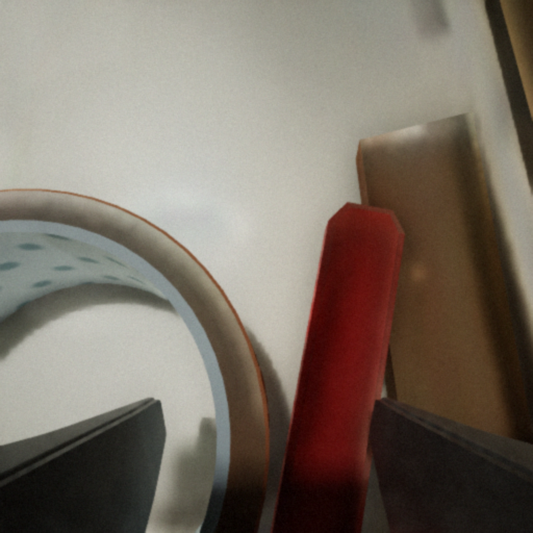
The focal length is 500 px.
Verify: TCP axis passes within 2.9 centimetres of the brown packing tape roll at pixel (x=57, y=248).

no

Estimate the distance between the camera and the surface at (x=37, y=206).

approx. 10.2 centimetres

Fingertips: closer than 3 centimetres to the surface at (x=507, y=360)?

no

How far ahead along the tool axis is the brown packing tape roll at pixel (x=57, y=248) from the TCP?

approx. 2.7 centimetres

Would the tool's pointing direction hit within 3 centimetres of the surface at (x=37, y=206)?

no

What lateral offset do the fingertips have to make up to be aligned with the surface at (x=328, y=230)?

1.6 centimetres right

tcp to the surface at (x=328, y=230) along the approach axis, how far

approx. 4.7 centimetres

